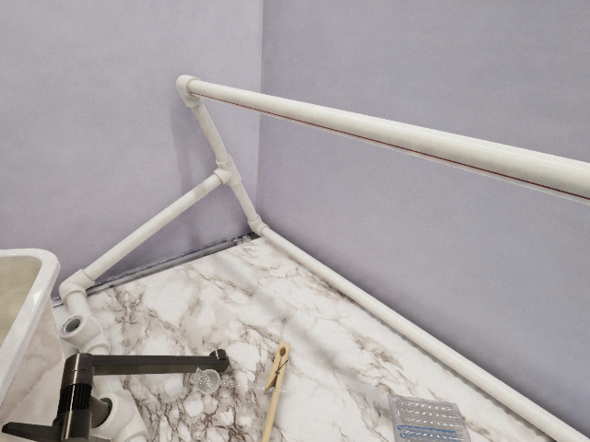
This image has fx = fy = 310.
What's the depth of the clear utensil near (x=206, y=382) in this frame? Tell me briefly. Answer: Somewhere near 39.4 centimeters.
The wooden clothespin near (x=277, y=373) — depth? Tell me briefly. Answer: Roughly 42.6 centimeters.
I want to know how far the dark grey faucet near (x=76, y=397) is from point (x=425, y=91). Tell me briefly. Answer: Roughly 55.0 centimeters.
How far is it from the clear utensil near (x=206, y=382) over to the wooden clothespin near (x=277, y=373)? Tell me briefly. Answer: roughly 9.6 centimeters
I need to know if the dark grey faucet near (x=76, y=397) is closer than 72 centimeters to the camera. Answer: Yes.
